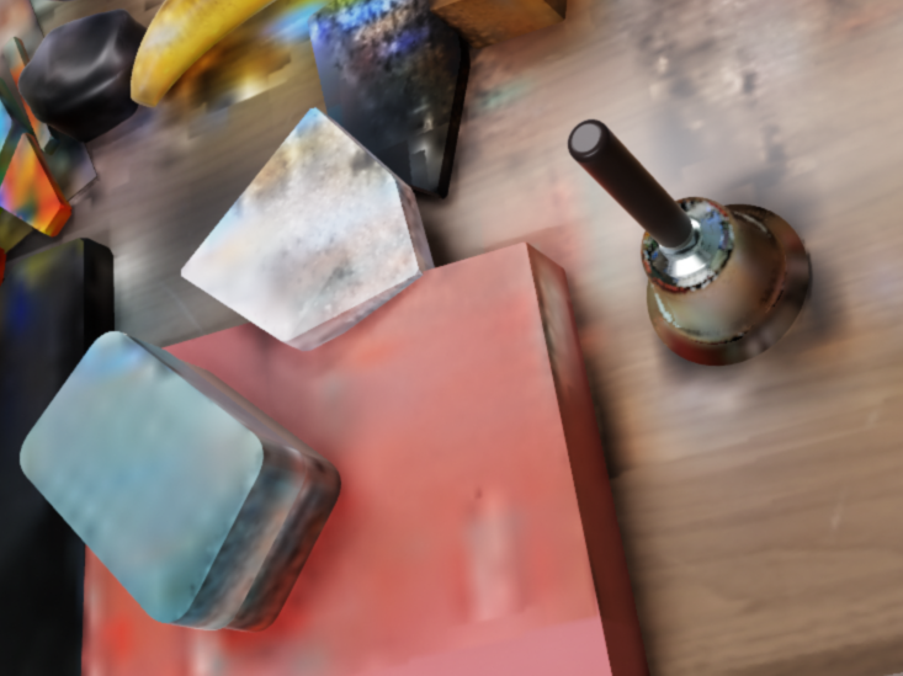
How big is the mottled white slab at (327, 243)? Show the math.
True size ≈ 8.2 cm
Opposite edges: (260, 327), (388, 168)
Size in pixels = sqrt((388 - 260)^2 + (327 - 168)^2) = 204 px
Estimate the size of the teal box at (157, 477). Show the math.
True size ≈ 12.3 cm
Opposite edges: (53, 399), (296, 581)
Size in pixels = sqrt((296 - 53)^2 + (581 - 399)^2) = 304 px
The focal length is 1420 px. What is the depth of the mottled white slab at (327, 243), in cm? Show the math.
Distance from the camera = focal length * true size / size in pixels = 1420 * 8.2 / 204 = 57.1 cm
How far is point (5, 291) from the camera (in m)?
0.694
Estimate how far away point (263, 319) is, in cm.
56.1
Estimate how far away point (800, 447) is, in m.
0.490
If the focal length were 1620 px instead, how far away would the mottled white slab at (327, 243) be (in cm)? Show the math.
Distance from the camera = focal length * true size / size in pixels = 1620 * 8.2 / 204 = 65.1 cm
